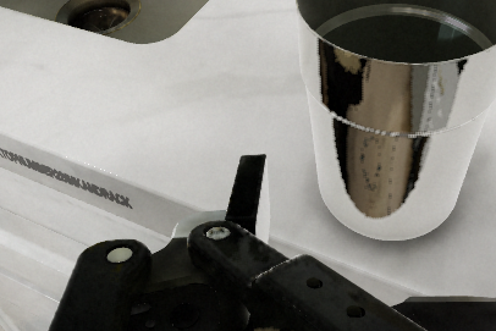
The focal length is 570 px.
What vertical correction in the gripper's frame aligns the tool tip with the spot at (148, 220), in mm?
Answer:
down: 69
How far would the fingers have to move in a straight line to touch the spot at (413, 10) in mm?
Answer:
72
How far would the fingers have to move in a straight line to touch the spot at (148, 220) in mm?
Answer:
148
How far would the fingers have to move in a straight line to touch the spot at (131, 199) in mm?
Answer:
146
